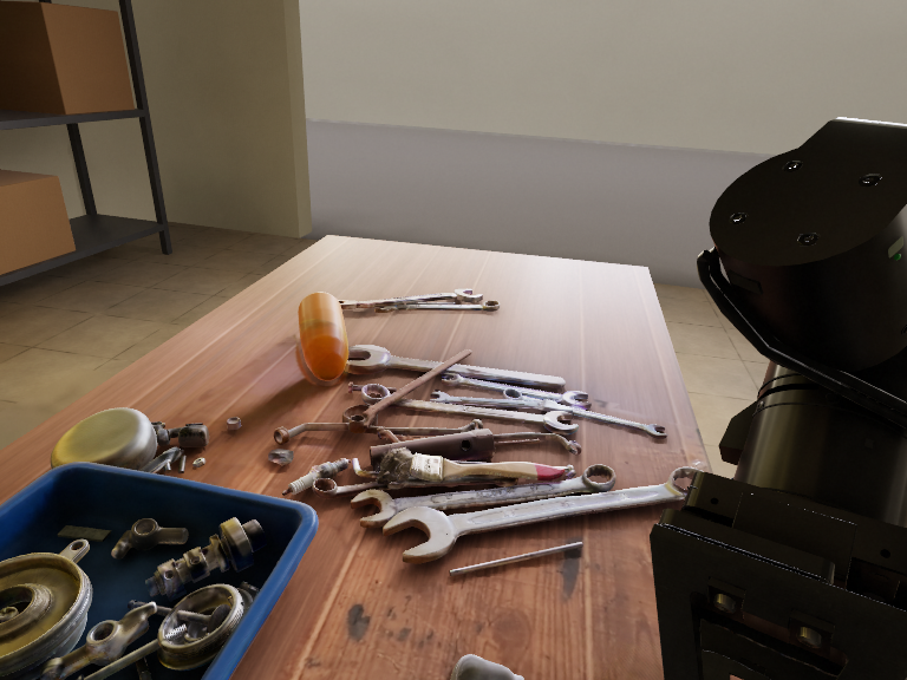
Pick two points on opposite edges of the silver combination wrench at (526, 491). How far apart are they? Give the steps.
True span: about 17.3 cm
Endpoints: (379, 508), (615, 481)
Span in pixels = sqrt((615 - 379)^2 + (508 - 481)^2) = 238 px
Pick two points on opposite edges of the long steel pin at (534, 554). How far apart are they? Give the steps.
True span: about 9.2 cm
Endpoints: (449, 573), (583, 544)
Span in pixels = sqrt((583 - 449)^2 + (573 - 544)^2) = 137 px
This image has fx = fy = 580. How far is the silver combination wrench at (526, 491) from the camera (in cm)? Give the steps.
Distance from the camera = focal length * true span / span in pixels = 580 * 17.3 / 238 = 42.2 cm
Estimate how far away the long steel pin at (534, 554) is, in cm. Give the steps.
Distance from the camera = focal length * true span / span in pixels = 580 * 9.2 / 137 = 38.9 cm
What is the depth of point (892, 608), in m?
0.143
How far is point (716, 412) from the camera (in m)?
1.792
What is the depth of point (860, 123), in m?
0.196
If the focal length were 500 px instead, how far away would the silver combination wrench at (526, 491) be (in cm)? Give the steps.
Distance from the camera = focal length * true span / span in pixels = 500 * 17.3 / 238 = 36.3 cm
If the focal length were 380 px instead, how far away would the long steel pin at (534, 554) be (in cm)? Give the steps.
Distance from the camera = focal length * true span / span in pixels = 380 * 9.2 / 137 = 25.5 cm
